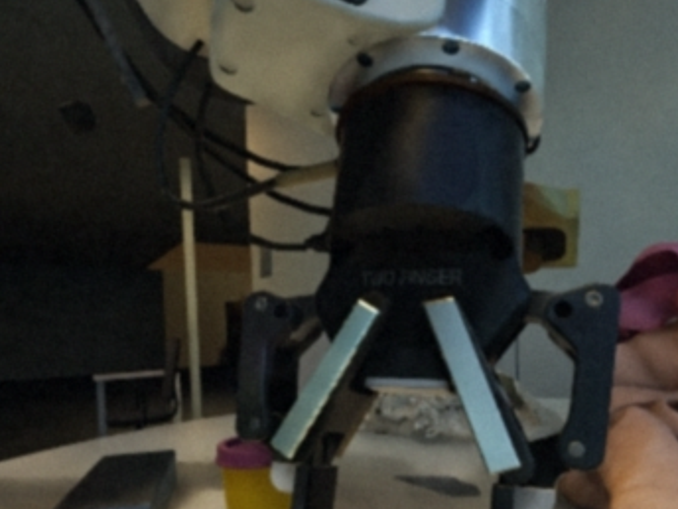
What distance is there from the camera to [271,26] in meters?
0.182

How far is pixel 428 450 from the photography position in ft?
1.426

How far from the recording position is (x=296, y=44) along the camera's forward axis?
0.187m

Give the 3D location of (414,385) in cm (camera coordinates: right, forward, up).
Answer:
(2.8, 16.2, -4.6)

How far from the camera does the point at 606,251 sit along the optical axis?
940mm

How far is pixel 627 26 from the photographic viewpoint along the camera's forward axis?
0.955 m

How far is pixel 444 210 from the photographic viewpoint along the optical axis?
6.25 inches

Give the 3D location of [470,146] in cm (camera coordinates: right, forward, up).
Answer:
(4.6, 16.7, 3.4)

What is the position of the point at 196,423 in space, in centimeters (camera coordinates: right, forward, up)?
(-17.4, 62.8, -22.0)

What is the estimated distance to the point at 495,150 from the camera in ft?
0.560

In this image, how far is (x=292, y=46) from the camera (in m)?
0.188

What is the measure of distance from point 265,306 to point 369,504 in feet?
0.636

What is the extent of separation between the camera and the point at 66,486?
0.398m
